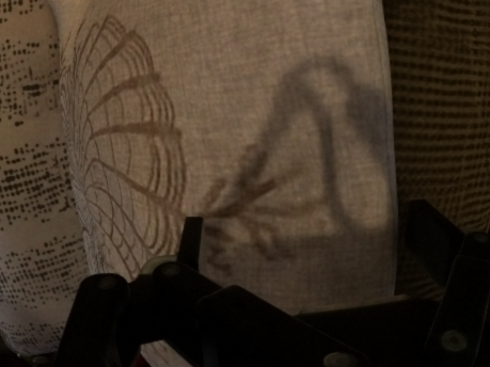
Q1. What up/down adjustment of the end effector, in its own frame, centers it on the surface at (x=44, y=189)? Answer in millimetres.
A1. down by 86

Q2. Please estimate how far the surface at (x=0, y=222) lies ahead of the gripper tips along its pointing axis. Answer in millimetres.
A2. 220

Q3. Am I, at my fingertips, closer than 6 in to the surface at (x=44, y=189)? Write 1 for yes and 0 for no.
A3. 0

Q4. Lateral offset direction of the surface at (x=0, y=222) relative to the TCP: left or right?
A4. left

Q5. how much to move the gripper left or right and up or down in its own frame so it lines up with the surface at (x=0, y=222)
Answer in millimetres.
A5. left by 302, down by 122

